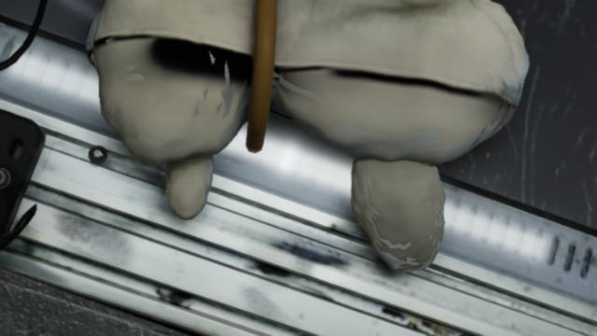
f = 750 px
Q1. Camera distance of the cream plush toy at pixel [458, 58]? [inches] Number only.
A1. 15.2

Q2. Tell me the distance from the camera to the surface at [344, 51]. [inches] Number only.
A2. 14.8

Q3. i need the depth for the surface at [64, 231]
[inches] Number only.
A3. 16.2

Q4. What's the straight distance from the surface at [345, 63] over to the cream plush toy at pixel [458, 58]? [inches] Number only.
A4. 2.4

Q5. Is the surface at [345, 63] in excess of 7.3 inches from the lens? Return a boolean.
A5. true

